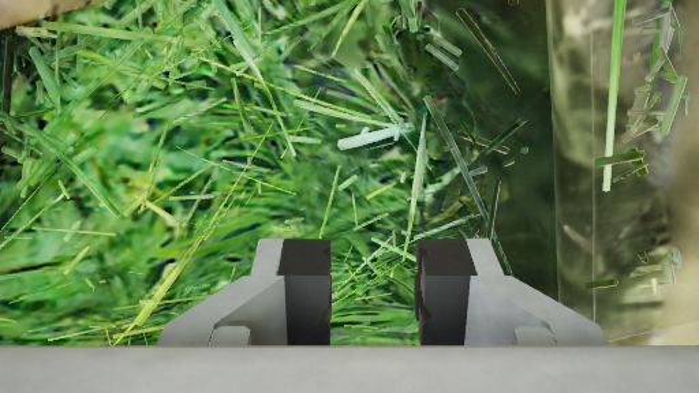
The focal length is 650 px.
Operator: Give me the depth of the chive stalk located at (619,11). Tell me briefly.
Robot: Approximately 0.367 m.
Operator: Quick sanity check: is the spot at (647,139) closer than 0.7 m to the end effector tips? Write 1 for yes and 0 for no.
Robot: 1
Operator: Side offset from my fingertips to the chive stalk located at (619,11)? Answer in a sentence.
Robot: It's 0.148 m to the right.
Operator: How far does the camera sit from the spot at (176,176)? Tell me briefly.
Robot: Looks like 0.410 m.
Operator: State the lateral offset of the spot at (176,176) with respect to the gripper tips. Tell me briefly.
Robot: From here, 0.115 m to the left.
Operator: Along the viewing direction, how far away is the spot at (552,66)? Answer in a sentence.
Robot: Its depth is about 0.395 m.
